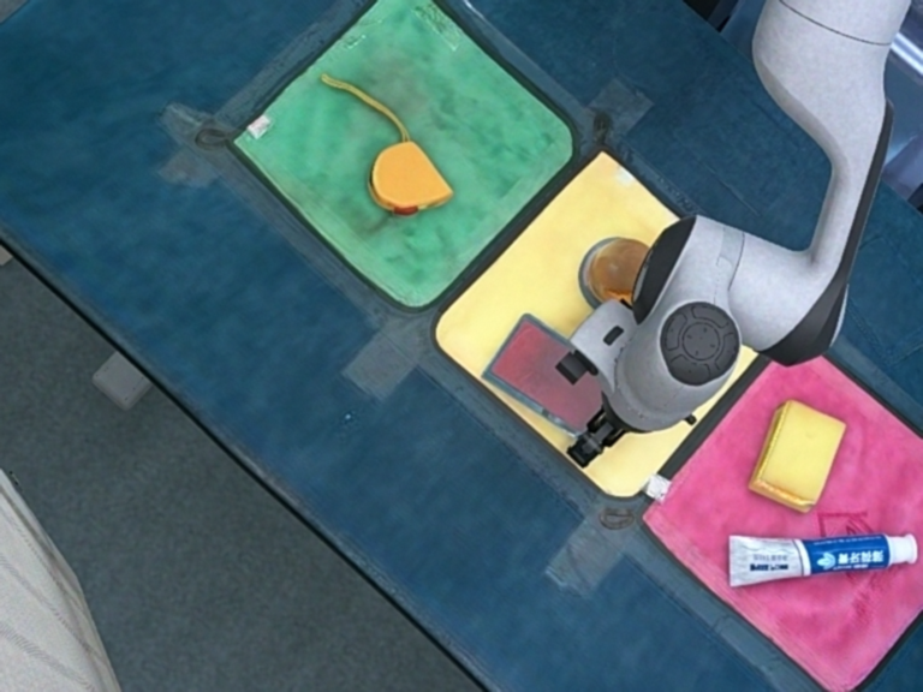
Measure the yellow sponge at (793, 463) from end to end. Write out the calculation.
Real size ≈ 10.4 cm
Edges: (779, 502), (814, 409)
Size in pixels = √((814 - 779)² + (502 - 409)²) = 99 px
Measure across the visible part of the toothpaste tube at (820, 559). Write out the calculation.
Real size ≈ 17.2 cm
Edges: (729, 561), (895, 558)
Size in pixels = √((895 - 729)² + (561 - 558)²) = 166 px
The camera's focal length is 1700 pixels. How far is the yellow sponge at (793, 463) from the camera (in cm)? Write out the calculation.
Distance = focal length × real size / size in pixels = 1700 × 10.4 / 99 = 178.6 cm
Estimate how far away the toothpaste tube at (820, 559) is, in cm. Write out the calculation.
Distance = focal length × real size / size in pixels = 1700 × 17.2 / 166 = 176.1 cm
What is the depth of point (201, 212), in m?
1.786
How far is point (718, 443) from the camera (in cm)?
179.9
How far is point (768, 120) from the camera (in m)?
1.904
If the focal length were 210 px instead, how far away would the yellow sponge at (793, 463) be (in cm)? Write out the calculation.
Distance = focal length × real size / size in pixels = 210 × 10.4 / 99 = 22.1 cm
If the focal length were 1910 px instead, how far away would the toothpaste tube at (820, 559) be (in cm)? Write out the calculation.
Distance = focal length × real size / size in pixels = 1910 × 17.2 / 166 = 197.9 cm
